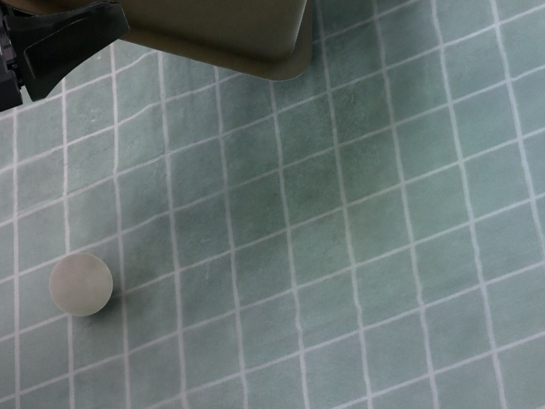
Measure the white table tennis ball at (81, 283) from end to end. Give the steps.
Actual size ≈ 4.0 cm
Edge pixels: (81, 252), (81, 316)
Size in the image = 316 - 252 = 64 px
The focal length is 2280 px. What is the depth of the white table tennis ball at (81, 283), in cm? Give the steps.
Depth = focal length · actual size / size in the image = 2280 · 4.0 / 64 = 142.5 cm
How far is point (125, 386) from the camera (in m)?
1.413
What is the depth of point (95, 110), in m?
1.567
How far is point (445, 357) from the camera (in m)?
1.317
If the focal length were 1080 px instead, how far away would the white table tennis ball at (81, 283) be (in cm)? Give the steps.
Depth = focal length · actual size / size in the image = 1080 · 4.0 / 64 = 67.5 cm
